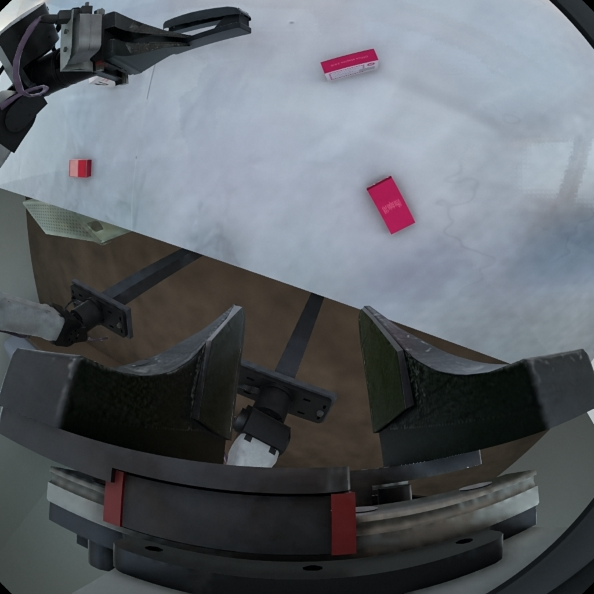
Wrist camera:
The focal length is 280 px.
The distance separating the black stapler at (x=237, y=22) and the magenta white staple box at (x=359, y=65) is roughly 149 mm.
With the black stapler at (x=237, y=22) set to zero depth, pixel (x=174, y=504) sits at -181 mm.
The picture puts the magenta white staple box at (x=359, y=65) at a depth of 246 mm.
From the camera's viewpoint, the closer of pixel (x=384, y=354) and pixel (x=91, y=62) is pixel (x=384, y=354).
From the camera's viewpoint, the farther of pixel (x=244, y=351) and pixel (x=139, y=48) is pixel (x=244, y=351).
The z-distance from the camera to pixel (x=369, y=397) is 126 mm.
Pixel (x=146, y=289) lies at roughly 706 mm from the camera.
